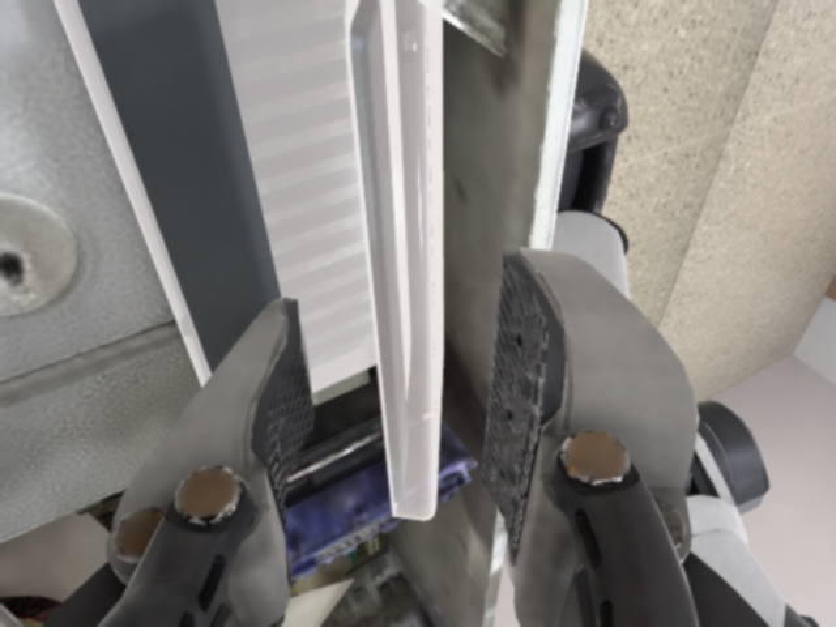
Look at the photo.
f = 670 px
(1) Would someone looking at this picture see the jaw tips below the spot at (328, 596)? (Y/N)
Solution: N
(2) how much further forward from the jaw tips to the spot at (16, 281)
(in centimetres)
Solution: approximately 1.9 cm
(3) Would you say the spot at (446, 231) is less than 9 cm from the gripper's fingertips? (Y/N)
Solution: N
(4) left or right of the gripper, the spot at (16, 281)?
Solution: left
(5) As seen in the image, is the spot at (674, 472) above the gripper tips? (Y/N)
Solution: N
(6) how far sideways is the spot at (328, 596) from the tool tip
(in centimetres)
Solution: 3.7 cm to the left
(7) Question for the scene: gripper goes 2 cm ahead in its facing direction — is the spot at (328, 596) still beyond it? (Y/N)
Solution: Y
